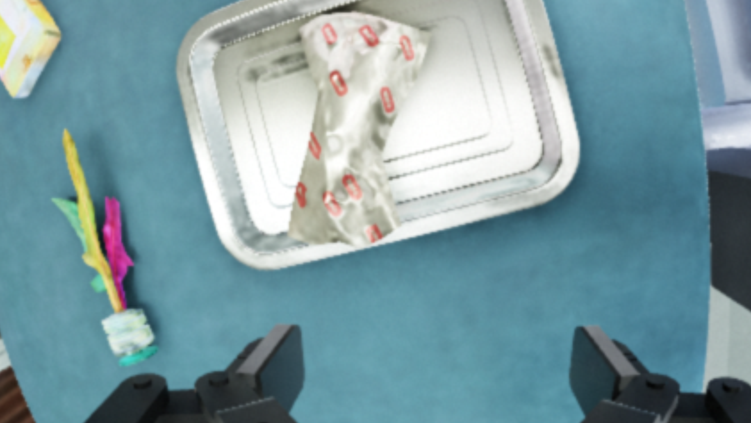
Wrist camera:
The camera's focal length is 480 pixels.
The side of the gripper that the yellow packet is on is the left.
To face the silver wrapper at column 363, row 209 head-on, the hand should translate 4 centimetres left and 2 centimetres up.
To be level with the silver wrapper, the gripper must still advance 14 centimetres.
